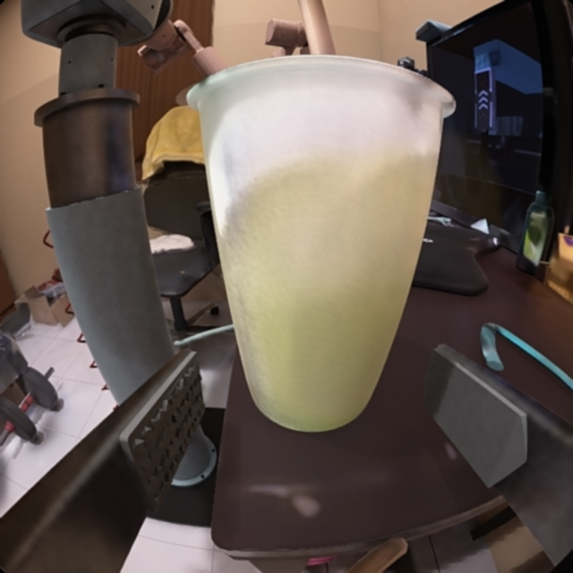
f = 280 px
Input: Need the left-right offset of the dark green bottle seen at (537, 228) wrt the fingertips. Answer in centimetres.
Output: Right 28.5 cm.
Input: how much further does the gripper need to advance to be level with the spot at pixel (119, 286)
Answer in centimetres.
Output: 28.6 cm.
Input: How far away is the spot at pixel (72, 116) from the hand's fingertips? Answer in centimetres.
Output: 43.2 cm.
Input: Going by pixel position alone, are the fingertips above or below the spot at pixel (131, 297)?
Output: Below.
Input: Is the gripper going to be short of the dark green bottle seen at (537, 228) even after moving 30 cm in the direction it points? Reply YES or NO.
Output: NO.
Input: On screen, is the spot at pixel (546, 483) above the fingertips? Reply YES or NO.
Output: NO.
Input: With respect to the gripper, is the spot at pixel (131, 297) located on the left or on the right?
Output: Left.
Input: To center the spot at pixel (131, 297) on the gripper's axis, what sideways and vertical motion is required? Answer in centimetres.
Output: Left 26.1 cm and down 2.7 cm.
